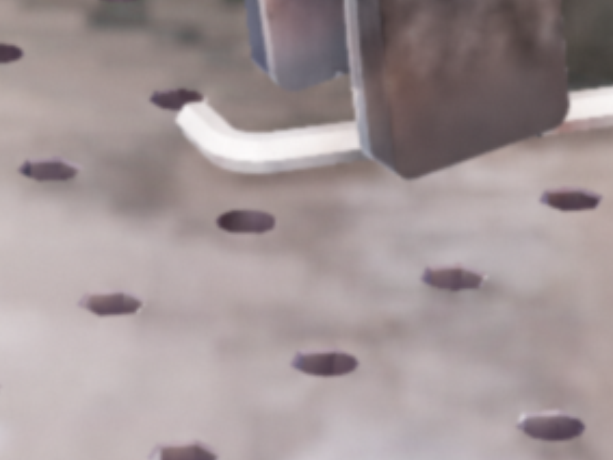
Are the camera and the hex key at column 310, row 152 more than 0.19 metres apart? Write 1 for yes and 0 for no.
1
Estimate the distance between the camera and the surface at column 148, row 448. Measure in m. Digits only.
0.404
How far away does the surface at column 336, row 179 sit from the point where this was shot (m)? Digits only.
0.466
